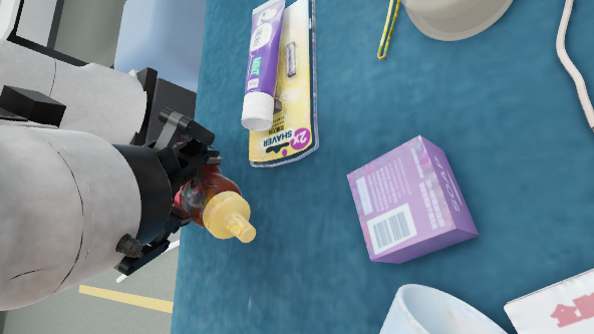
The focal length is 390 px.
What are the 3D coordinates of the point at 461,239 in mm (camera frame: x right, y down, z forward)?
(114, 50, 271)

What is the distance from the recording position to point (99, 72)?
654mm

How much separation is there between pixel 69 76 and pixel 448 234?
1.967 feet

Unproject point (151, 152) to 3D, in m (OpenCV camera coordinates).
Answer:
(-0.103, -0.010, 0.271)

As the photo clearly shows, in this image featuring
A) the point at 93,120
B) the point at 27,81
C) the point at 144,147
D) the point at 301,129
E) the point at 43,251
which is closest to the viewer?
the point at 43,251

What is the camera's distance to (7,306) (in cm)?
16.6

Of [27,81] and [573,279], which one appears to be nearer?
[573,279]

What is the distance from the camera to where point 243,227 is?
0.314 metres

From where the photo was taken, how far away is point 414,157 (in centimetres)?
27.2

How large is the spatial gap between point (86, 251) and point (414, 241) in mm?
194

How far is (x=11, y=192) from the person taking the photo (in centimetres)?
14.8

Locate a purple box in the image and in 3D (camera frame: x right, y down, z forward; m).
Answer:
[404,221], at (0.074, 0.037, 0.267)

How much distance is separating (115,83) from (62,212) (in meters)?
0.556

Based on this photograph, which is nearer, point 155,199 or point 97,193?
point 97,193

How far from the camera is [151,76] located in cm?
69.3

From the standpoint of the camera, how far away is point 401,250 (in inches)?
10.53

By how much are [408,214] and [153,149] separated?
0.187 metres

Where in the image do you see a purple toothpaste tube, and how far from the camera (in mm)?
(259,92), 406 mm

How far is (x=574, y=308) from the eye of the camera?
0.199 metres
